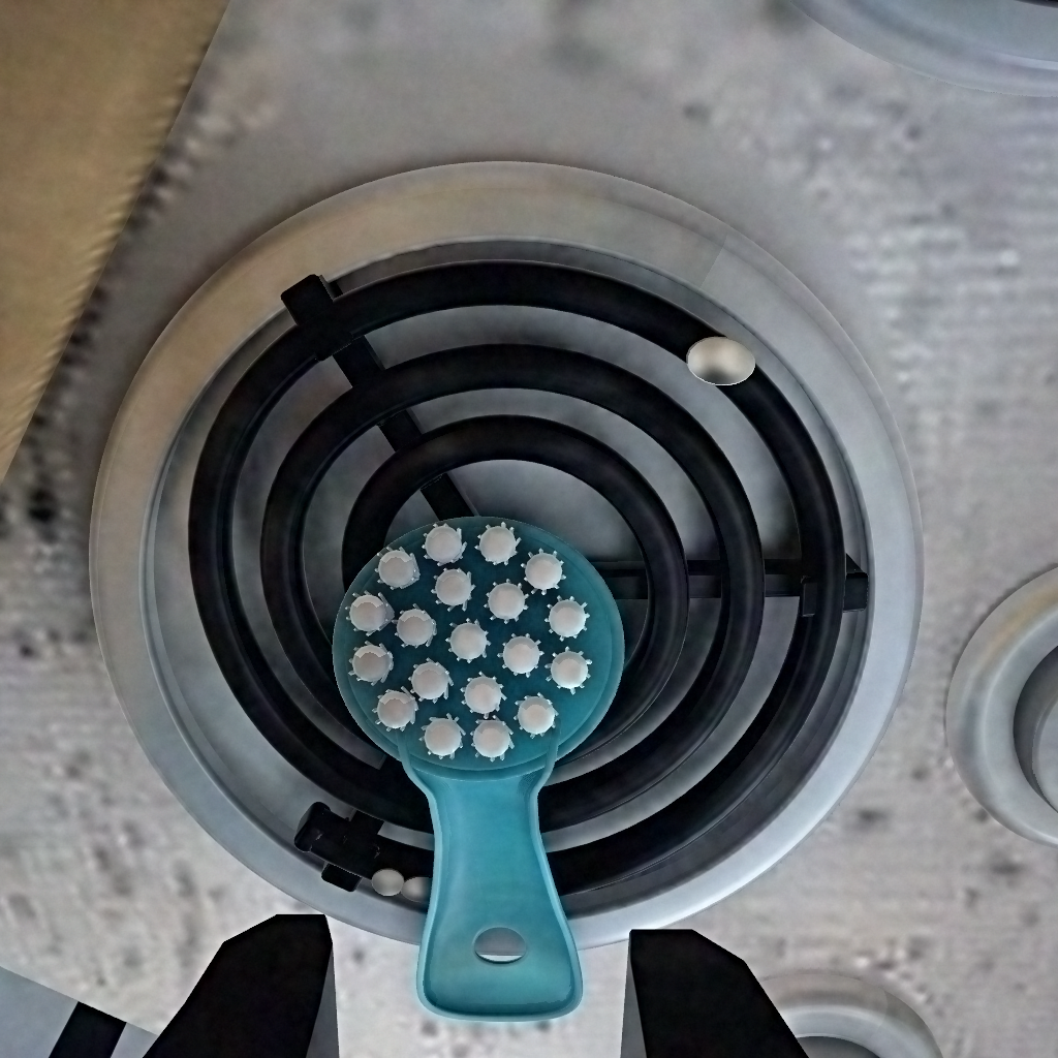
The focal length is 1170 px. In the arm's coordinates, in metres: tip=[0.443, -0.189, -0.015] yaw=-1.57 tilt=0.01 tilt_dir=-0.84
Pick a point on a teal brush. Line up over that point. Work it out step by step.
Teal brush: pixel (442, 653)
Where the gripper would land: (491, 827)
Error right in the image ≈ -0.007 m
Error up in the image ≈ 0.031 m
Image right, in the arm's axes = (cos(yaw), sin(yaw)) = (cos(-1.57), sin(-1.57)) = (0.001, -1.000)
Image up, in the arm's axes = (-sin(yaw), cos(yaw)) = (1.000, 0.001)
Move = error right × image right + error up × image up = -0.007 × (0.001, -1.000) + 0.031 × (1.000, 0.001) = (0.031, 0.007) m
Target = tip + move = (0.443, -0.189) + (0.031, 0.007) = (0.474, -0.182) m
Length of the move = √(0.031² + 0.007²) = 0.032 m
Lined up to begin with (within 0.02 m)? 0.032 ≥ 0.02, so no
